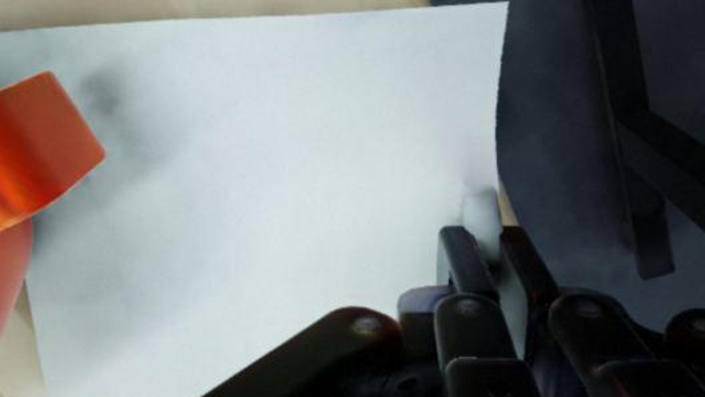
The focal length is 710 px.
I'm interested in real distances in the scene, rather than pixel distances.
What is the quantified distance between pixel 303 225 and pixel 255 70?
0.04 meters

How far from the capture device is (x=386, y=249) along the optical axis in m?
0.18

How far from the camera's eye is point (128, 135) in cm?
21.9

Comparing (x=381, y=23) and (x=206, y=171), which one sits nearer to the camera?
(x=381, y=23)

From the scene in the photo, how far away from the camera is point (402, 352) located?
117 millimetres

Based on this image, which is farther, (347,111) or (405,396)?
(347,111)

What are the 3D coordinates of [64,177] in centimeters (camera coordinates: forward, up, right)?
(16.7, 0.5, -6.7)

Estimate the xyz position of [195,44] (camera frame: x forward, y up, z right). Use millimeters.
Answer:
(196, 42, -43)

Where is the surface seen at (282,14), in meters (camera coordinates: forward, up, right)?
(0.222, 0.057, -0.022)

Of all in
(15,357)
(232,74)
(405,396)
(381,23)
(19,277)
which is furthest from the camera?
(15,357)

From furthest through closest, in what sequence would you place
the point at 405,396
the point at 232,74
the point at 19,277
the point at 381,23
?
the point at 19,277 > the point at 232,74 > the point at 381,23 > the point at 405,396

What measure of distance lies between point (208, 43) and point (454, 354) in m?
0.12

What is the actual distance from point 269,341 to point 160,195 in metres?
0.06

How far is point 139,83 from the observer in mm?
209

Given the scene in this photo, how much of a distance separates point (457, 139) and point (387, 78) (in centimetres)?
2.4

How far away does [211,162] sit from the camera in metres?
0.21

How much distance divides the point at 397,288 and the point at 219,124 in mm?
69

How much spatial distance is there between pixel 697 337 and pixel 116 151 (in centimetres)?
17.4

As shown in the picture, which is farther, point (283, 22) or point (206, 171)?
point (206, 171)

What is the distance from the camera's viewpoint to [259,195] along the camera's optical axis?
20.5 cm

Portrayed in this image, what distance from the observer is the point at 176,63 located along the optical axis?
0.20 meters

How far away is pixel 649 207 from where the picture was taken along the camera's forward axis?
1208 millimetres

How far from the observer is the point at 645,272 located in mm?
1253
